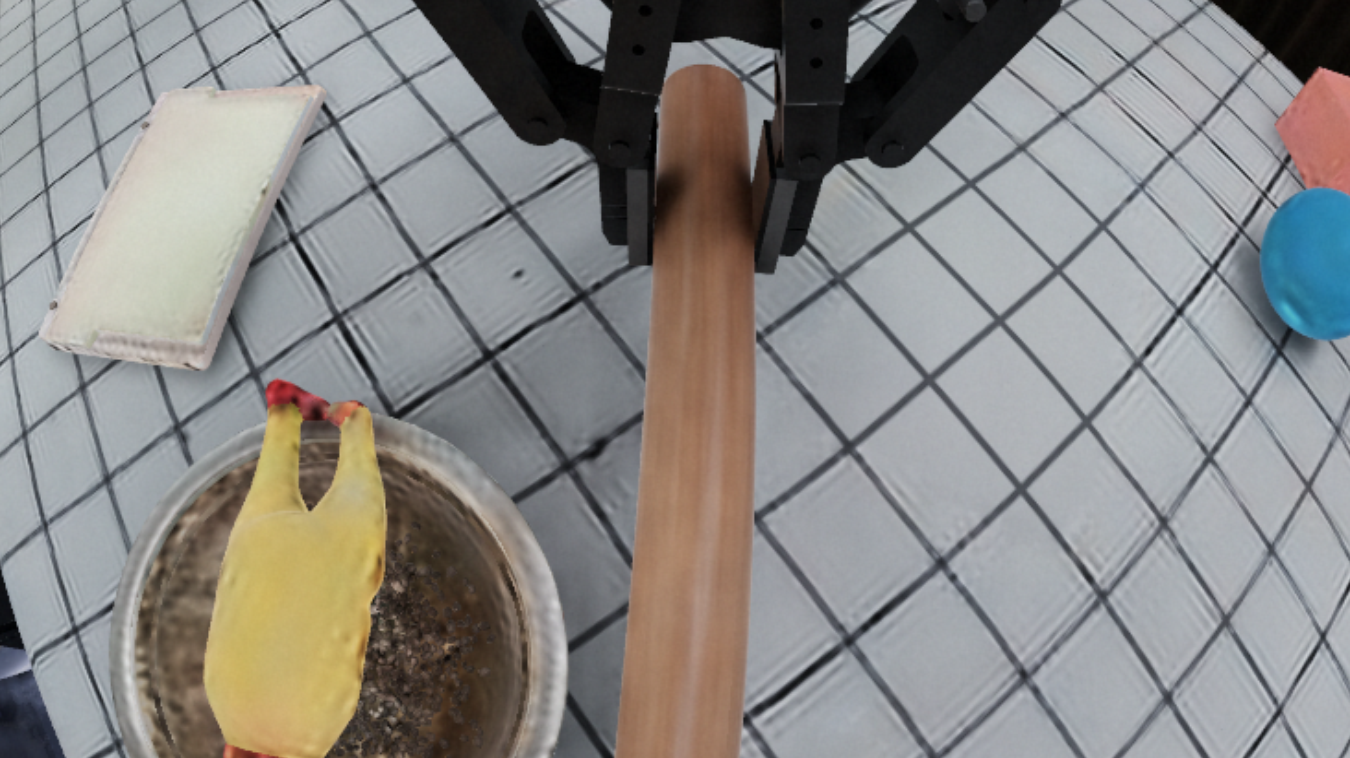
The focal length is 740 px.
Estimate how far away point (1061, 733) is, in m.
0.173
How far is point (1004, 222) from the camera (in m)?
0.246
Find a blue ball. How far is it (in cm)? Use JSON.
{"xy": [1308, 259], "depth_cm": 17.6}
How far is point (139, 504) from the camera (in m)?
0.240
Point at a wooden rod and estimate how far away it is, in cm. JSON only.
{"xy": [672, 657], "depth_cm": 13.4}
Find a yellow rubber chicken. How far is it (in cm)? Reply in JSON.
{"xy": [316, 609], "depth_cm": 14.6}
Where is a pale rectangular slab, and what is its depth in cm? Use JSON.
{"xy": [118, 288], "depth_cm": 26.8}
